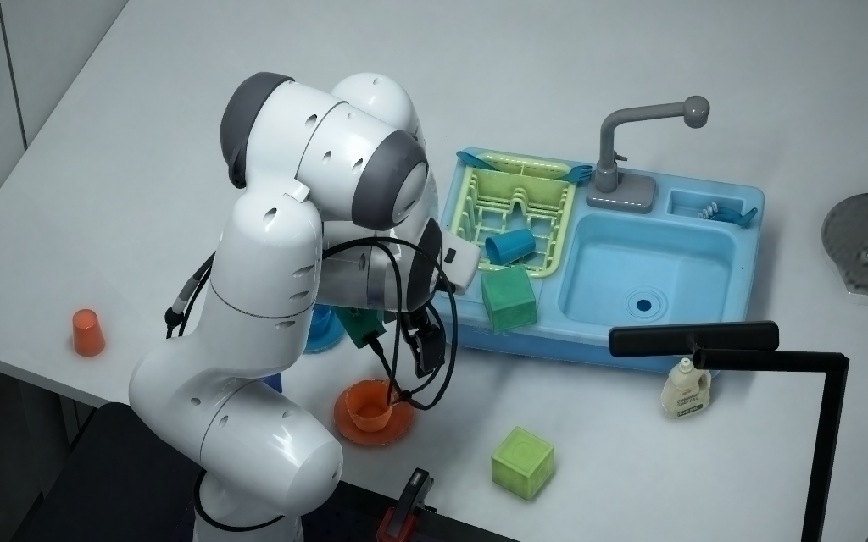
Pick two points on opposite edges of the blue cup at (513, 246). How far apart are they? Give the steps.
Real size ~ 6.3 cm
Endpoints: (486, 253), (534, 241)
Size in pixels = sqrt((534 - 486)**2 + (253 - 241)**2) = 49 px
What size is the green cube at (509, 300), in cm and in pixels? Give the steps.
Real size ~ 7.4 cm
Endpoints: (501, 269), (516, 327)
Size in pixels = sqrt((516 - 501)**2 + (327 - 269)**2) = 60 px
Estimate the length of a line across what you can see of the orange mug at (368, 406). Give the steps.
Real size ~ 6.3 cm
Endpoints: (366, 380), (371, 431)
Size in pixels = sqrt((371 - 366)**2 + (431 - 380)**2) = 51 px
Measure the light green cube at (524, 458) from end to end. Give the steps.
Real size ~ 7.3 cm
Endpoints: (507, 489), (537, 437)
Size in pixels = sqrt((537 - 507)**2 + (489 - 437)**2) = 60 px
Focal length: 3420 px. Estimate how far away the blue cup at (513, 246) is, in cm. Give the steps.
Depth = focal length * real size / size in pixels = 3420 * 6.3 / 49 = 439.7 cm
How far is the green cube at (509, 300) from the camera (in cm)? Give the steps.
Depth = focal length * real size / size in pixels = 3420 * 7.4 / 60 = 421.8 cm
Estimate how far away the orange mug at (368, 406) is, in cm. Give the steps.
Depth = focal length * real size / size in pixels = 3420 * 6.3 / 51 = 422.5 cm
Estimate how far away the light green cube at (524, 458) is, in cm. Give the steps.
Depth = focal length * real size / size in pixels = 3420 * 7.3 / 60 = 416.1 cm
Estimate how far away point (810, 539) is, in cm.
388.1
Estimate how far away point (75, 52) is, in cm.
450.6
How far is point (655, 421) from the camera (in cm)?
416.5
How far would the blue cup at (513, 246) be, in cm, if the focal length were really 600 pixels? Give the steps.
Depth = focal length * real size / size in pixels = 600 * 6.3 / 49 = 77.1 cm
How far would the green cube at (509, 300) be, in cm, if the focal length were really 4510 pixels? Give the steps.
Depth = focal length * real size / size in pixels = 4510 * 7.4 / 60 = 556.2 cm
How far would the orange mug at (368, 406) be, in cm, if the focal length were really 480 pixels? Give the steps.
Depth = focal length * real size / size in pixels = 480 * 6.3 / 51 = 59.3 cm
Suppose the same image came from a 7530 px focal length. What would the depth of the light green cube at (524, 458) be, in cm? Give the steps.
Depth = focal length * real size / size in pixels = 7530 * 7.3 / 60 = 916.1 cm
